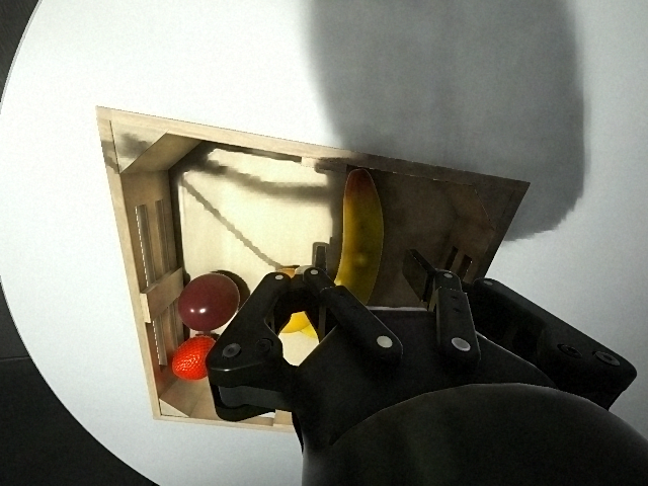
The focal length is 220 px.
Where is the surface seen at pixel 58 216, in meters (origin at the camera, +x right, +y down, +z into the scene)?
(-0.257, -0.026, 0.212)

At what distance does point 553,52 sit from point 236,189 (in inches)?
10.60

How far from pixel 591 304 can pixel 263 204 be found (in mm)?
374

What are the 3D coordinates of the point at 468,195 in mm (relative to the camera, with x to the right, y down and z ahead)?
(107, -35, 163)

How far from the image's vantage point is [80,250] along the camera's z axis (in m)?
0.225

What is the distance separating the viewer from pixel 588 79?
0.170 meters

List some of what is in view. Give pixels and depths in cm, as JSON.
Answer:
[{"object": "yellow banana", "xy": [356, 200], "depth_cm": 16.9}, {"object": "dark red plum", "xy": [206, 291], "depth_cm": 19.4}]

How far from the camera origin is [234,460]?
0.364m

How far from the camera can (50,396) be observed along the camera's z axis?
3.356 ft

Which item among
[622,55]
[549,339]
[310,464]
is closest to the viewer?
[310,464]

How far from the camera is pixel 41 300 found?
24.8 cm

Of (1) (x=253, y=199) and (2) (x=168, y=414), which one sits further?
(2) (x=168, y=414)

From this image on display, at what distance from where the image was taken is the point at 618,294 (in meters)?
0.241

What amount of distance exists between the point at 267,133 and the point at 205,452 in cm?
48.7

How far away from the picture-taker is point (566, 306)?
248 millimetres

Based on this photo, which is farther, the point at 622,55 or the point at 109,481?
the point at 109,481

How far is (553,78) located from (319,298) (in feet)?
0.806

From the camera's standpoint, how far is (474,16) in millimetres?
157
